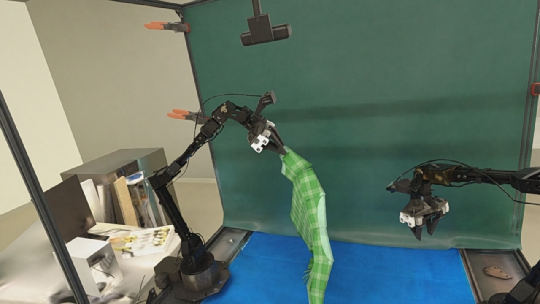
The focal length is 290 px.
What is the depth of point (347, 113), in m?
1.08
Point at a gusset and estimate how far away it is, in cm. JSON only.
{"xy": [501, 274], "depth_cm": 92.8}
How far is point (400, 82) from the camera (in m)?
0.99
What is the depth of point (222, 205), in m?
1.44
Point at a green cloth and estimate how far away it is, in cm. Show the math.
Pixel: (311, 218)
Edge pixels: (297, 154), (324, 295)
Apparent span = sqrt((324 - 297)^2 + (295 - 154)^2) = 144 px
Real span ≈ 38.7 cm
Distance from the camera = focal length * real span / apparent span = 290 * 38.7 / 144 = 77.9 cm
